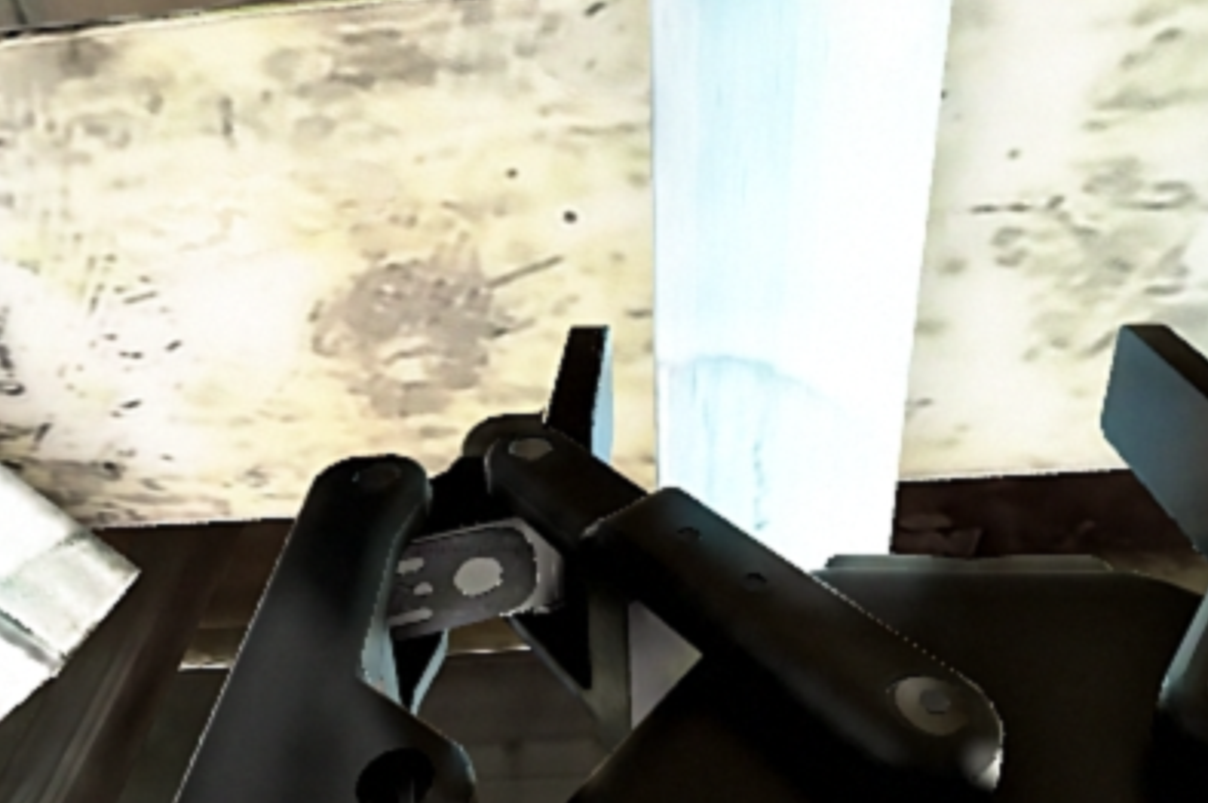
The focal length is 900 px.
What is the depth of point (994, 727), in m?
0.07
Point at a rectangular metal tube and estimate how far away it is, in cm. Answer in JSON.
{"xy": [804, 114], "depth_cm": 23.4}
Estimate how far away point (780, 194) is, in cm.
24.3
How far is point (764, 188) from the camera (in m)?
0.24
